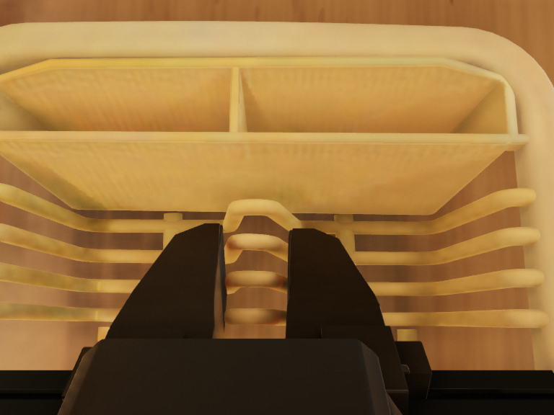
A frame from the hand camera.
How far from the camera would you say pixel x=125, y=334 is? 3.1 in
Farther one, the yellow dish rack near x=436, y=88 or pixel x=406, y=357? the yellow dish rack near x=436, y=88
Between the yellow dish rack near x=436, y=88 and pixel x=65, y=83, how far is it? 3.2 in
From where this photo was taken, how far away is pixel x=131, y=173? 4.7 in
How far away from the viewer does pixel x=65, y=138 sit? 4.1 in
